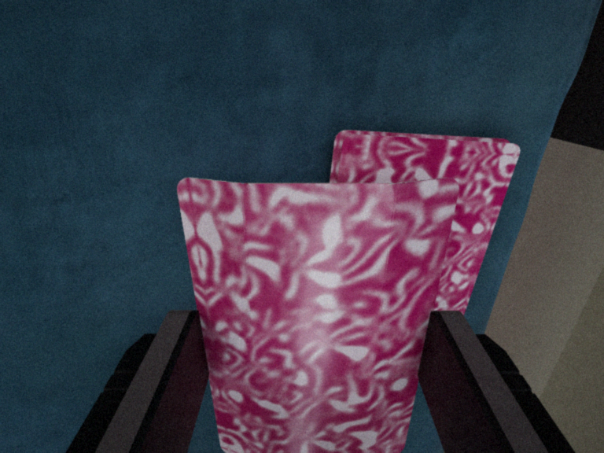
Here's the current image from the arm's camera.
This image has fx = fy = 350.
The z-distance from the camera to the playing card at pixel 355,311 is 76 mm.
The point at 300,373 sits 85 mm from the camera.
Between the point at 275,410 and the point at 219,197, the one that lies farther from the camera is the point at 275,410.
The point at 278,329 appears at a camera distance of 79 mm.
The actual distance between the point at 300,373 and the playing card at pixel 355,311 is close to 23 mm.
